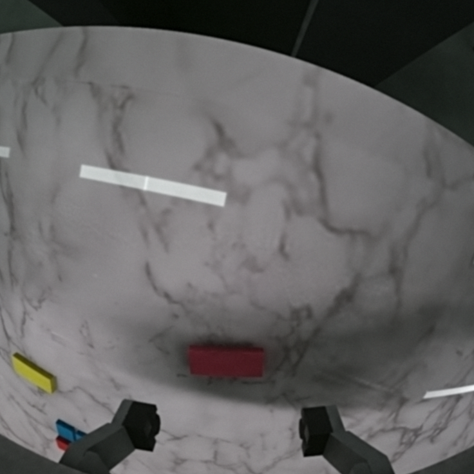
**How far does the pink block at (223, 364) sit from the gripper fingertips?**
Close to 1.7 inches.

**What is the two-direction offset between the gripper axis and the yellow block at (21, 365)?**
Move 7.0 inches left and 1.6 inches down.

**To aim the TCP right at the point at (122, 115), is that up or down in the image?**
The answer is up.

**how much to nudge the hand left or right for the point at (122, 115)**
For the point at (122, 115): 2.3 inches left.

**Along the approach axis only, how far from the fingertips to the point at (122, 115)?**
Close to 2.0 inches.

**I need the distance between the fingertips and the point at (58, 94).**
7.6 inches.

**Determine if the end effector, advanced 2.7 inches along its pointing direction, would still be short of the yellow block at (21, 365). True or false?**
False.

